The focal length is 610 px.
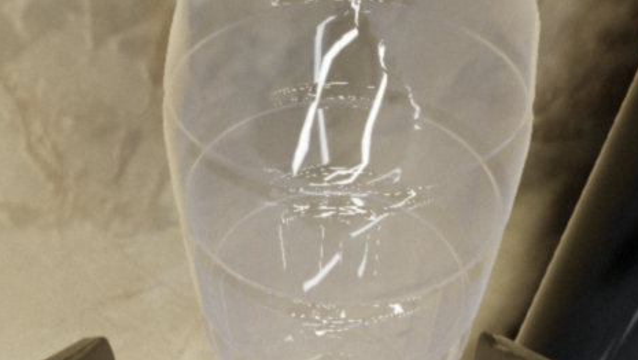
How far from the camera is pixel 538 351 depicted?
168 millimetres

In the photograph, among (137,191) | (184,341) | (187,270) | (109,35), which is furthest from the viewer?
(184,341)

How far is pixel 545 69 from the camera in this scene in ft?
0.470

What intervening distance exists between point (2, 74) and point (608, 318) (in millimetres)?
155

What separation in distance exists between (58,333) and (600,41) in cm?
19.0

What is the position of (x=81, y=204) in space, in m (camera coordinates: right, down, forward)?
(-0.068, 0.007, 0.168)

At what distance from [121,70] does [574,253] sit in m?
0.117

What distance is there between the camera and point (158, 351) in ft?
0.710

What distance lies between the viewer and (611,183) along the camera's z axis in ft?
0.445

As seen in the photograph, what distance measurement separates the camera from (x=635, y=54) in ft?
0.463

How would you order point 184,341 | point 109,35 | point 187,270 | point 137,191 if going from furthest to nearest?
point 184,341 → point 187,270 → point 137,191 → point 109,35

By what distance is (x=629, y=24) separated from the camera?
0.447 feet

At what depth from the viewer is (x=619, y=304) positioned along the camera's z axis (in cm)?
14.4

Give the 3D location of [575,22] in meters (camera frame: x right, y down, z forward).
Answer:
(0.055, -0.034, 0.136)

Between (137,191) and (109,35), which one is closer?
(109,35)

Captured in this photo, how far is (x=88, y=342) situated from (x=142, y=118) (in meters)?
0.055

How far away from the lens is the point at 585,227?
0.477ft

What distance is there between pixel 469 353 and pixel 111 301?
0.127 metres

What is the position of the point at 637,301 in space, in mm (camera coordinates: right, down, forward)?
(72, 28, 141)

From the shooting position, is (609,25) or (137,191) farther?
(137,191)

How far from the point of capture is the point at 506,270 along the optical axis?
0.189 metres

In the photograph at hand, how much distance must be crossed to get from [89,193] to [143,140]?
0.085ft
